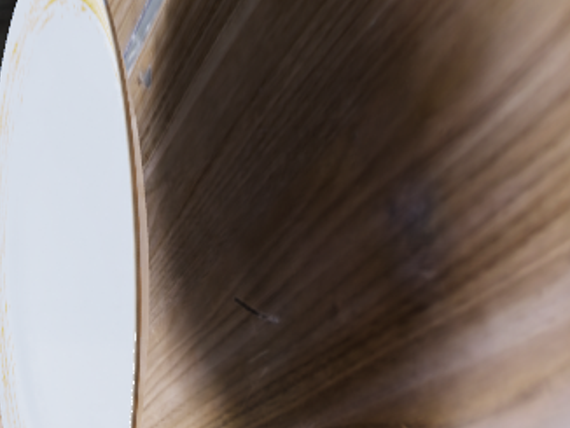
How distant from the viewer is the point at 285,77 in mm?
274

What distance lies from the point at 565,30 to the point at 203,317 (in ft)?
0.762

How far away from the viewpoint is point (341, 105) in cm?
24.5

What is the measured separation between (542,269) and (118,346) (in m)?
0.130

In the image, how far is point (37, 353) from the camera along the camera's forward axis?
1.018 ft

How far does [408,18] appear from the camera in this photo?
0.214 metres

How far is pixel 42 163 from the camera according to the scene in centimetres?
29.8

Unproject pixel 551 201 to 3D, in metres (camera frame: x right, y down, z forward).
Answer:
(0.071, -0.004, 0.171)

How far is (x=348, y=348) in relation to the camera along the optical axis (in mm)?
242

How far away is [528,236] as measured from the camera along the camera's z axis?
17.7 cm

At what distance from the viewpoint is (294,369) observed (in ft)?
0.889

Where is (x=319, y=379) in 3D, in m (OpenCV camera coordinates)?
(0.014, 0.064, 0.257)

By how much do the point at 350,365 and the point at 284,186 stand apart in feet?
0.259
